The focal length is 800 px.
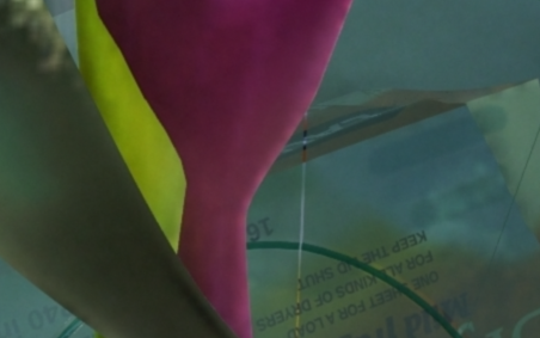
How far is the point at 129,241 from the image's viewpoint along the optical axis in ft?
0.300

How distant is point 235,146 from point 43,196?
0.092ft

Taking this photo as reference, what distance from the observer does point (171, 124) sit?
97 millimetres

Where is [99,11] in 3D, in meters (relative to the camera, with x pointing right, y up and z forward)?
(-0.018, 0.016, 0.083)

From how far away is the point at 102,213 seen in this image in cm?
8.8

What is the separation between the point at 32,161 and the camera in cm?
8.1

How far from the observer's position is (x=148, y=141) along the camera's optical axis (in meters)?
0.096

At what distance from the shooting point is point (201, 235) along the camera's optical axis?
118 mm

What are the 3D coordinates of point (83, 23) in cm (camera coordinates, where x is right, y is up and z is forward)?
(-2.0, 1.5, 8.4)

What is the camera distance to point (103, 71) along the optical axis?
8.7cm

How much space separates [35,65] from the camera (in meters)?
0.077

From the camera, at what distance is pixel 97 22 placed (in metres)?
0.084

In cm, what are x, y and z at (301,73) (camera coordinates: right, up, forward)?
(0.4, 1.2, 9.7)

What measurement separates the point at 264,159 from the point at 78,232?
0.098ft
